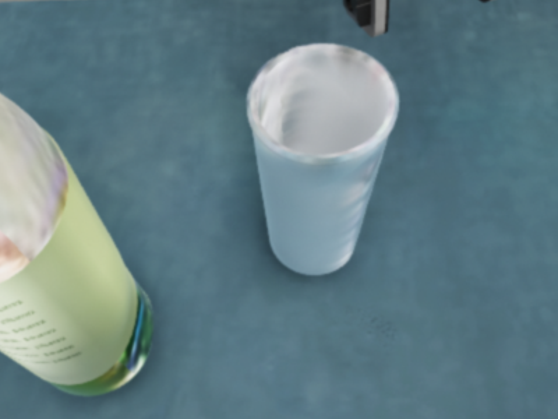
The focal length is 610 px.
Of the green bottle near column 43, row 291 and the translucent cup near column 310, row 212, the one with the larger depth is the translucent cup.
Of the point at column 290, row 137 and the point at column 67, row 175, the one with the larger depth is the point at column 290, row 137.
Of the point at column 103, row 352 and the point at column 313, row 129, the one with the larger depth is the point at column 313, row 129.
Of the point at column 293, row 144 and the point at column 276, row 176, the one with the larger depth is the point at column 293, row 144.
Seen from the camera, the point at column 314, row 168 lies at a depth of 0.220 meters.
